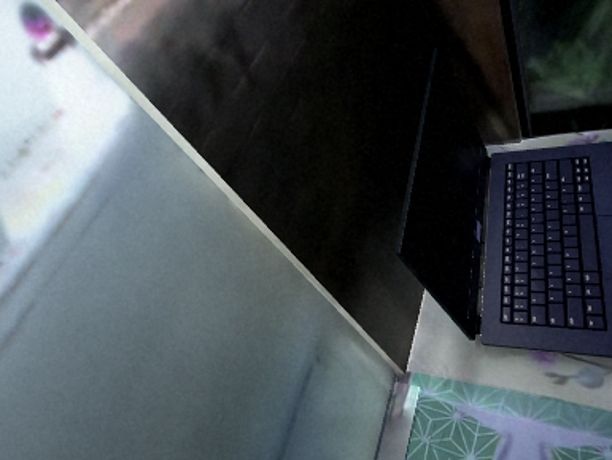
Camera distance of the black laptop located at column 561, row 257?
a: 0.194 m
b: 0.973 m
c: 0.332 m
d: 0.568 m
d
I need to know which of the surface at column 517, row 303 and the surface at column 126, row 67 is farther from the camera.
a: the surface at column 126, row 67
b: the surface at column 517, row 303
b
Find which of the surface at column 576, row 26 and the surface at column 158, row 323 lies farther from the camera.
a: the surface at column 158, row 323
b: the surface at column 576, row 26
b
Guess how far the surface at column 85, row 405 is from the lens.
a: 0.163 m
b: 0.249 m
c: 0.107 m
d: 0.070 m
b
